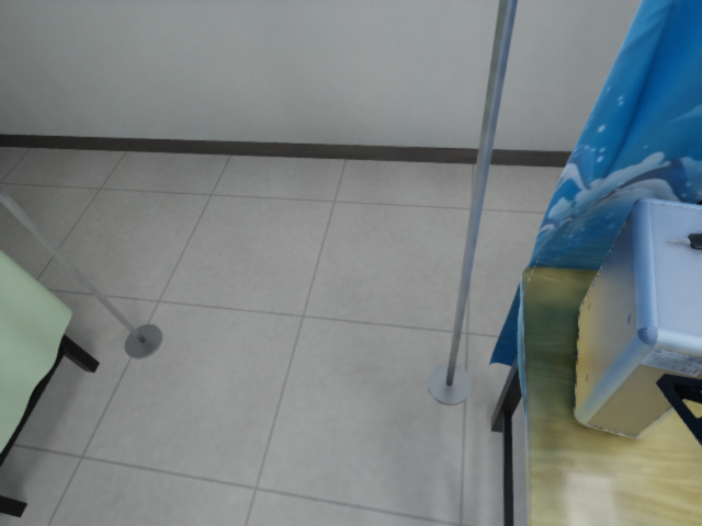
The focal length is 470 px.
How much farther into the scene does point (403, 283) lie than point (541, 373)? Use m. about 1.03 m
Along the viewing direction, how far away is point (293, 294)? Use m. about 1.81 m
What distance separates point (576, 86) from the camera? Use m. about 1.78 m
